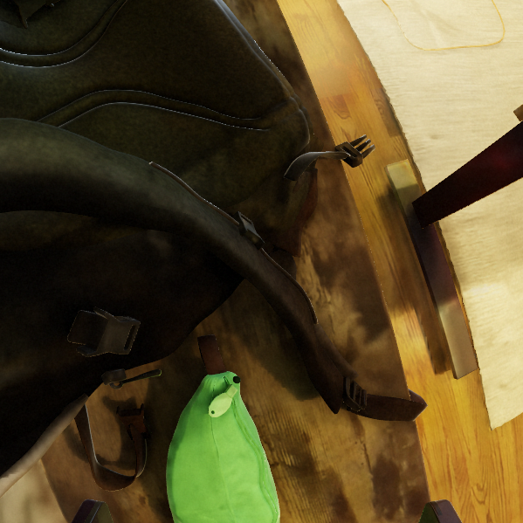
The TCP must translate sideways to align with the black backpack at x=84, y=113, by 4.9 in left.
Aiming the tool tip at point x=194, y=298 without moving forward requires 1.7 in left and 1.2 in up.
Measured at the fingertips, my distance to point x=209, y=456 is 6.3 in.
Along the tool axis, the black backpack sits beyond the tool tip by 5.7 in.
The TCP, moving up or down in the tool frame to center on the black backpack, needs to go 5.9 in up.
